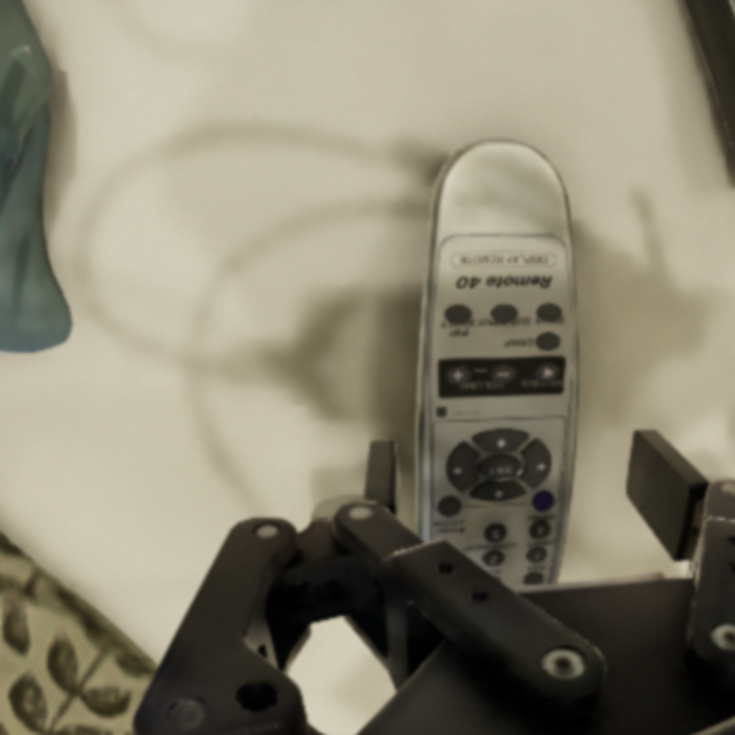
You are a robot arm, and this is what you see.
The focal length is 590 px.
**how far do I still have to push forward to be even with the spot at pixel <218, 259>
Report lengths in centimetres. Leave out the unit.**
1.2

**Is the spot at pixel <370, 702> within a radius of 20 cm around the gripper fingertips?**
yes

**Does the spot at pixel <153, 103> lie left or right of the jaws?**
left

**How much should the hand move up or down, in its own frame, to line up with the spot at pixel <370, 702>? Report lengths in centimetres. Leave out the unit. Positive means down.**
12.0

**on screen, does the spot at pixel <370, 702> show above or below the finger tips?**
below

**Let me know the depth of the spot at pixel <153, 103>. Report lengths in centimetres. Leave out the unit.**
14.1

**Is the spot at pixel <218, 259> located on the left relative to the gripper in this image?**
yes

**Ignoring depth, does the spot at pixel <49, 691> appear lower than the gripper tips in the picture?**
yes

